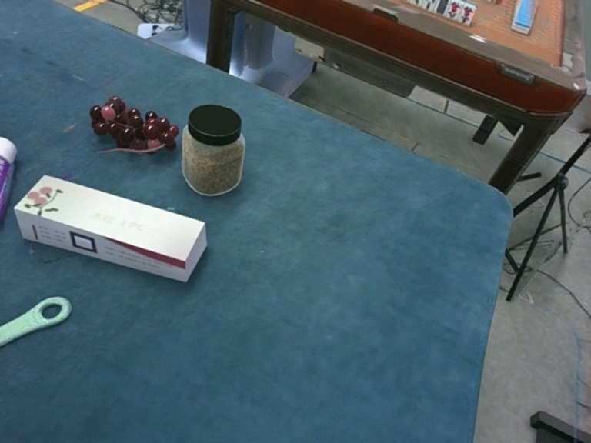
the light green brush at (31, 317) range from camera = 44.6 centimeters.
lens-to-long white carton at (162, 234) distance = 49.3 centimeters.
the blue white block at (525, 18) distance to camera = 123.6 centimeters.
sensor-to-glass jar at (209, 164) distance = 55.5 centimeters.
depth reading for the red grapes at (118, 107) = 63.1 centimeters.
distance from camera to the point at (589, 341) = 152.9 centimeters.
the point at (583, 440) distance to camera = 123.2 centimeters.
